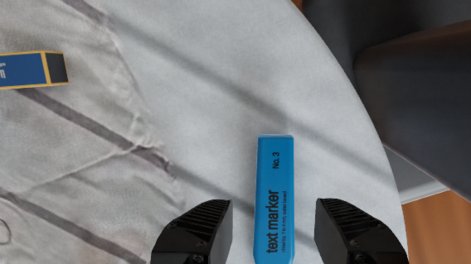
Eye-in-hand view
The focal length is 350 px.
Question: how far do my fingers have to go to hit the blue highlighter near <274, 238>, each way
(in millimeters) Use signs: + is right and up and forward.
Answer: [1, -20, 10]

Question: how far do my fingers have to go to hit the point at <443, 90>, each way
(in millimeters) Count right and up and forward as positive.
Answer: [159, 60, 142]

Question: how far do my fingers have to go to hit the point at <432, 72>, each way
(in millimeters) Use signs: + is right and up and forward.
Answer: [154, 76, 156]

